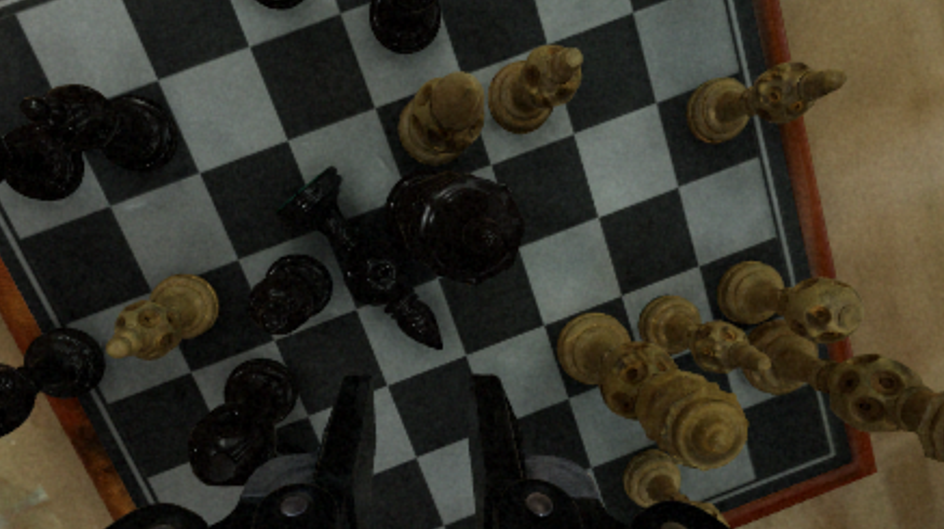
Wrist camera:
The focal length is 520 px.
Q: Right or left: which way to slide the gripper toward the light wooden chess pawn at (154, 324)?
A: Left.
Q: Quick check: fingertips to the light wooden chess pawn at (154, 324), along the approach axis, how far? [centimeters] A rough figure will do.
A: 6 centimeters.
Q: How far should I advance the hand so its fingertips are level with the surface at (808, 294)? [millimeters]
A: 84 millimeters.
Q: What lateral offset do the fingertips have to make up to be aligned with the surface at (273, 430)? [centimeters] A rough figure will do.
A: 5 centimeters left.
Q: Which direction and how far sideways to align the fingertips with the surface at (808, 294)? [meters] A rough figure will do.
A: 0.15 meters right.
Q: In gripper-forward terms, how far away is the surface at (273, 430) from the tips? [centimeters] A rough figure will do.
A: 5 centimeters.
